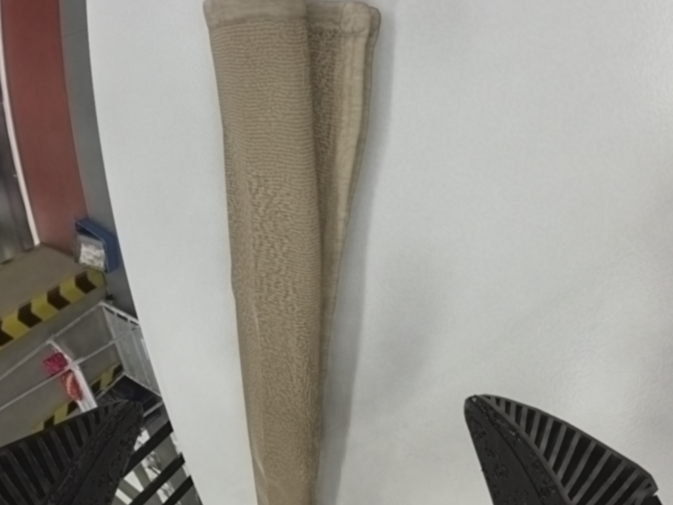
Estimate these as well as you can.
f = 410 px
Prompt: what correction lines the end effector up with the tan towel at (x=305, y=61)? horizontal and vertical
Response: right by 2 mm and up by 74 mm

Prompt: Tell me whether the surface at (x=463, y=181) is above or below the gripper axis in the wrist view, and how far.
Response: up by 21 mm

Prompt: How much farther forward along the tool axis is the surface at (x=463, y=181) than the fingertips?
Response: ~96 mm

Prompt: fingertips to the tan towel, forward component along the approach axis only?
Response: ~110 mm

